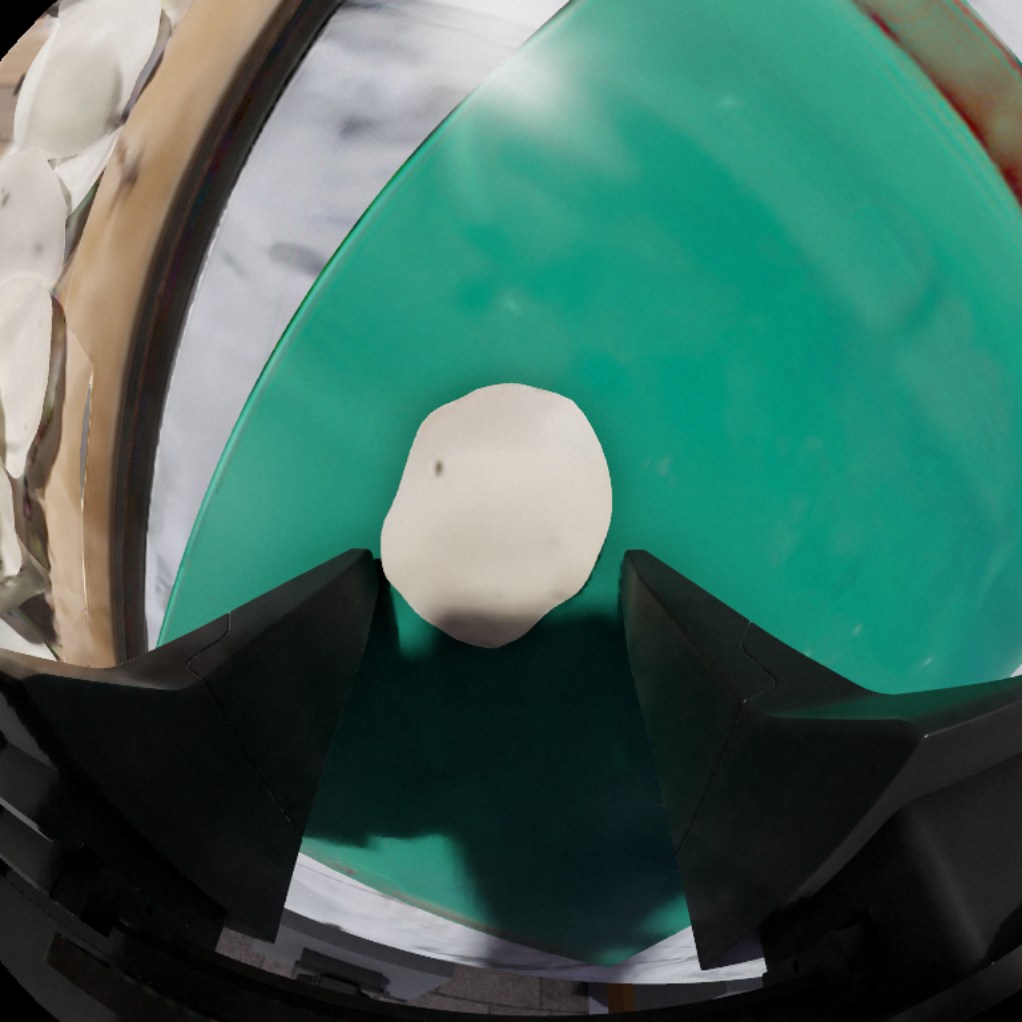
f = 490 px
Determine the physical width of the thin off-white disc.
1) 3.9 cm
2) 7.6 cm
1
